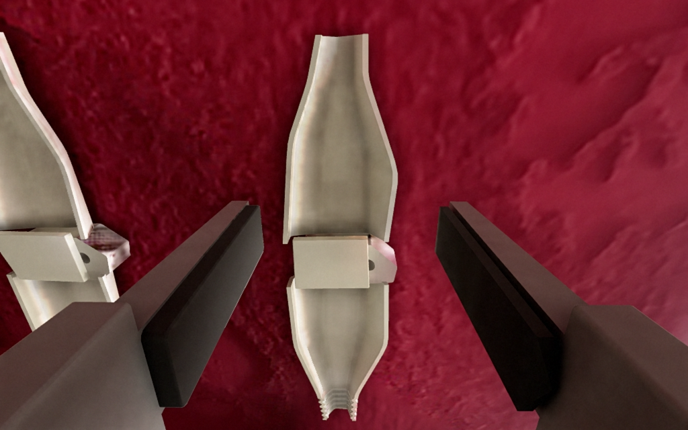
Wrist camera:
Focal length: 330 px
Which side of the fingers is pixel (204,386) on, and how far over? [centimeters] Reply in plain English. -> The left/right gap between the gripper fingers and pixel (204,386) measures 6 centimeters left.
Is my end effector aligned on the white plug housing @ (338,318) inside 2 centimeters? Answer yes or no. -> no
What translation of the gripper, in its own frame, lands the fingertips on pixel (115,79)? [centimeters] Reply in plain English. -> The fingertips will meet pixel (115,79) after a gripper-frame move of 7 centimeters left, 3 centimeters up and 3 centimeters forward.
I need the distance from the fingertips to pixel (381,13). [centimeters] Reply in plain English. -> The distance separating pixel (381,13) from the fingertips is 6 centimeters.
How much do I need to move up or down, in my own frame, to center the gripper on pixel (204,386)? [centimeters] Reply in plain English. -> Measured in the wrist cam image, pixel (204,386)'s vertical distance from the end effector's aim line is 8 centimeters down.
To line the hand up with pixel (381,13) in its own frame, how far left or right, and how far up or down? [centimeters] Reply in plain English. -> In the tool frame, pointing the fingers straight at pixel (381,13) calls for a shift of 1 centimeter right and 5 centimeters up.
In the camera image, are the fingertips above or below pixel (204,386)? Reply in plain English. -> In the camera image, the fingertips are above pixel (204,386).
